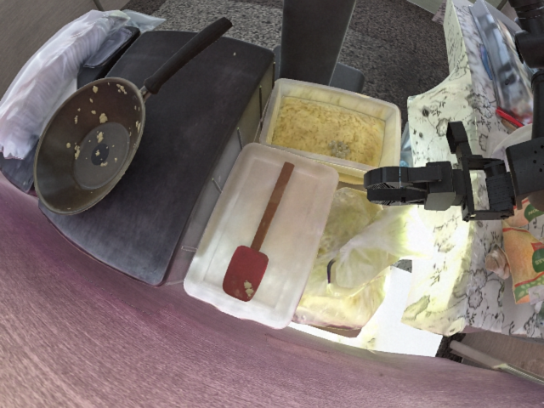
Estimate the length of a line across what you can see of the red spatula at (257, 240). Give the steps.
True size ≈ 25.9 cm
Opposite edges: (234, 297), (291, 163)
Apparent size = sqrt((291 - 234)^2 + (297 - 163)^2) = 146 px
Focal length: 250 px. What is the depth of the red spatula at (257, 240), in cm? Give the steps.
Distance from the camera = focal length * true size / apparent size = 250 * 25.9 / 146 = 44.3 cm
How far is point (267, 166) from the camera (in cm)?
46.9
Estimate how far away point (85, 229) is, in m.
0.339
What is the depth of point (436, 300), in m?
0.479
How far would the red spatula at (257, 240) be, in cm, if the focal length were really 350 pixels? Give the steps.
Distance from the camera = focal length * true size / apparent size = 350 * 25.9 / 146 = 62.1 cm
